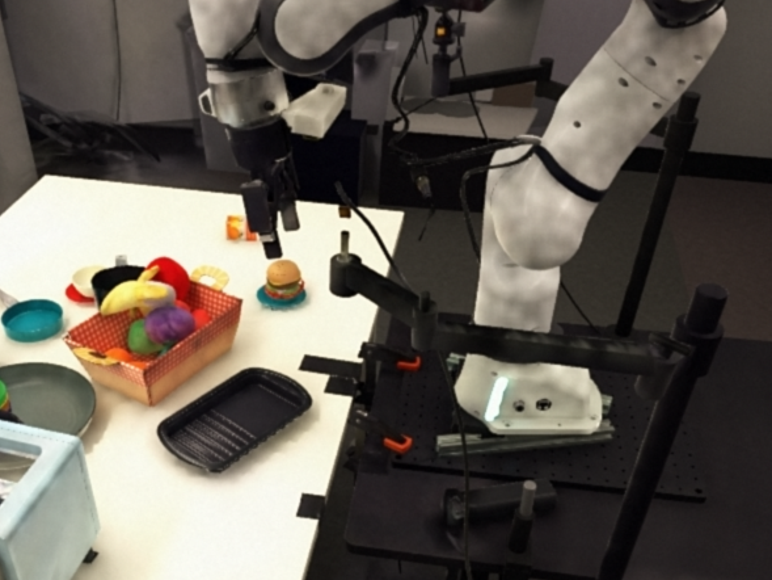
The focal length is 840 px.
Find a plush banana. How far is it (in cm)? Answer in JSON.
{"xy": [118, 298], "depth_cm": 142.7}
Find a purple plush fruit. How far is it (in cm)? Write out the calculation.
Pixel: (165, 332)
Endpoints: (144, 326), (195, 326)
Size in the image = 195 − 144 = 51 px
Real size ≈ 8.7 cm
Distance from the camera = focal length × real size ÷ size in the image = 840 × 8.7 ÷ 51 = 143.3 cm
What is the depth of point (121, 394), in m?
1.45
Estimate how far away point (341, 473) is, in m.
2.41
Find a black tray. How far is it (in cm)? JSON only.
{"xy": [248, 398], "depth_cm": 143.5}
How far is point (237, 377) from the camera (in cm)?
143.8
